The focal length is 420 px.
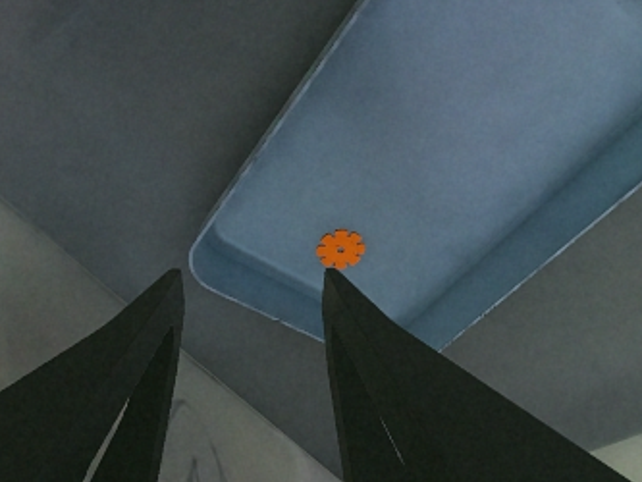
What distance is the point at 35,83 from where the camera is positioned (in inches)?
7.99

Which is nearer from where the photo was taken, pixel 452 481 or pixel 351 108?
pixel 452 481

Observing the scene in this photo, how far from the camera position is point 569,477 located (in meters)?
0.052

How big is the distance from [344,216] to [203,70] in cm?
12.6

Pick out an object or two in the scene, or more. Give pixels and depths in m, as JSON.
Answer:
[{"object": "blue container", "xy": [440, 162], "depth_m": 0.263}]

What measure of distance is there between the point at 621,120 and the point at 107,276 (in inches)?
13.30

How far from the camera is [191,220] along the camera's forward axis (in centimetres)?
26.8

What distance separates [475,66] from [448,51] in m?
0.018

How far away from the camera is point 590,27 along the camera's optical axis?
0.226 metres

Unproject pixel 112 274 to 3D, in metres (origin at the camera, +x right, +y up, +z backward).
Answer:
(-0.147, -0.022, -0.286)

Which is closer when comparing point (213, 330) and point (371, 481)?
point (371, 481)

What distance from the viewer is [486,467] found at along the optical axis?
0.052m

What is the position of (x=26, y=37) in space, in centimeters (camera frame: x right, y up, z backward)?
(-15.2, 10.5, -18.9)

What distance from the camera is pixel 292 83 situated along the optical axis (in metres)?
0.223

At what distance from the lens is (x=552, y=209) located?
0.910ft

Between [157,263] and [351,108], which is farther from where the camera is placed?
[157,263]

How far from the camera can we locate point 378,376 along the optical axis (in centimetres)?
7.3

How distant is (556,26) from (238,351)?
0.990 ft
